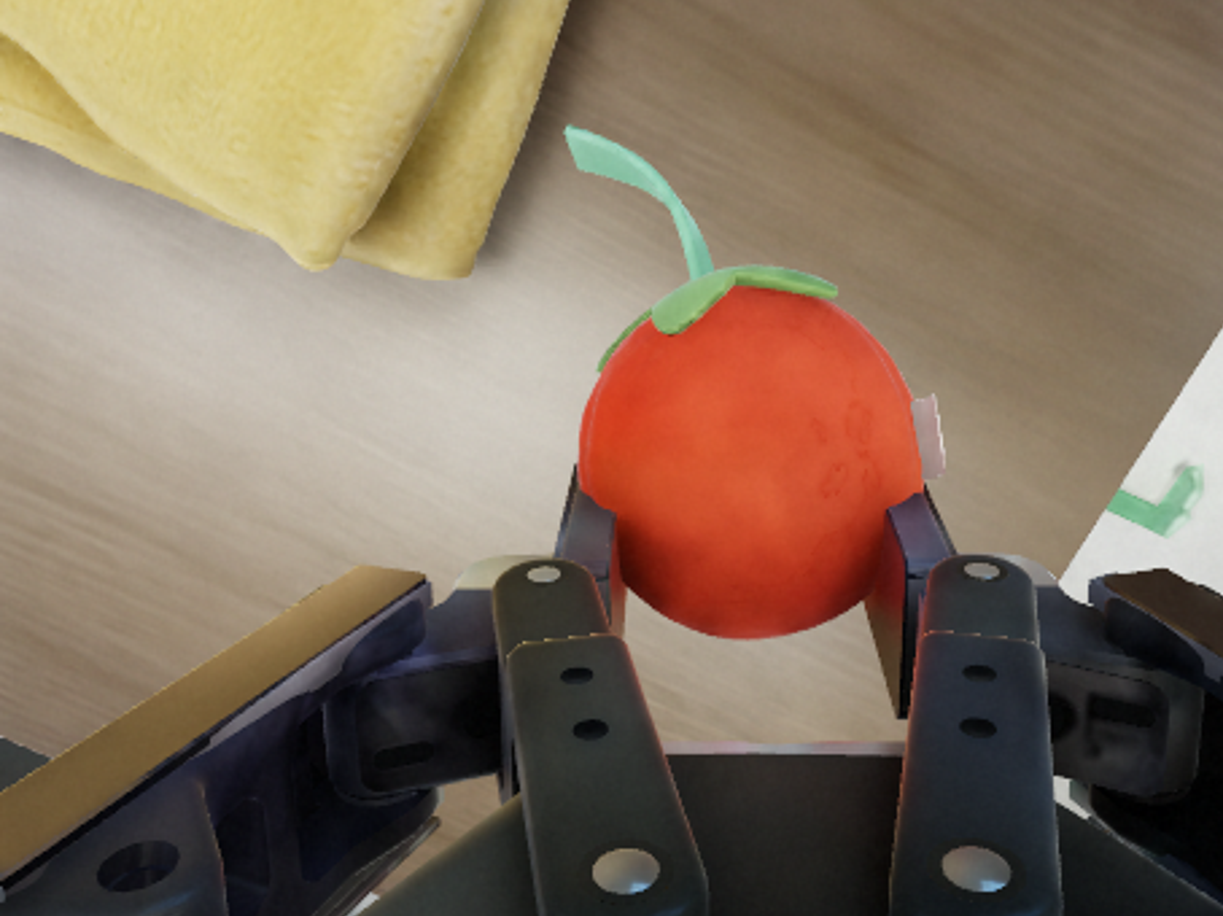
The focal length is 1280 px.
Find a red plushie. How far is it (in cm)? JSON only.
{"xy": [731, 494], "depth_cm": 16.3}
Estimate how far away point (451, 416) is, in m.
0.28
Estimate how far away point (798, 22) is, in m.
0.26
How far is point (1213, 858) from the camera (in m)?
0.13
